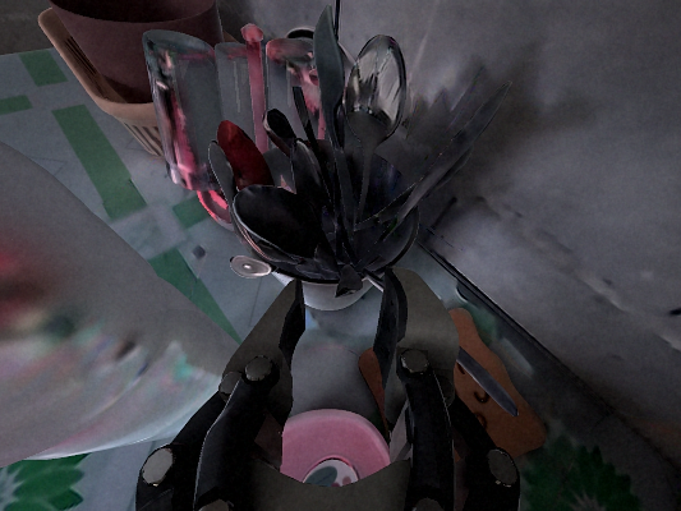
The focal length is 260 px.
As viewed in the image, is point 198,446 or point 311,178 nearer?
point 198,446

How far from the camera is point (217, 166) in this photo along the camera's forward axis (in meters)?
0.124

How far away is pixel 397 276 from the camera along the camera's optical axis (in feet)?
0.298

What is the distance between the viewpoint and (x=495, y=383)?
11.7 cm

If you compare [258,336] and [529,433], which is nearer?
[258,336]

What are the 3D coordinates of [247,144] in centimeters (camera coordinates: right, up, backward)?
(-4.8, 5.9, -13.8)

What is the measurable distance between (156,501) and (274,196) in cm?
10.6

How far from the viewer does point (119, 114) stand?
1.023 ft

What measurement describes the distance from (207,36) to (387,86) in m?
0.308

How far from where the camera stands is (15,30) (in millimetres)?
1144

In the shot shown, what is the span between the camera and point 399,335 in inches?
3.20

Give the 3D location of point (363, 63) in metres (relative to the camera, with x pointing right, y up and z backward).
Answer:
(0.015, 0.123, -0.162)

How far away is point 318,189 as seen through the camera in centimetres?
16.3

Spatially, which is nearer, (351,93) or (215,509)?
(215,509)

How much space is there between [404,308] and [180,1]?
56.3cm

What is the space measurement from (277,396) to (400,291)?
5.4cm

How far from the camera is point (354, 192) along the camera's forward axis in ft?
0.883
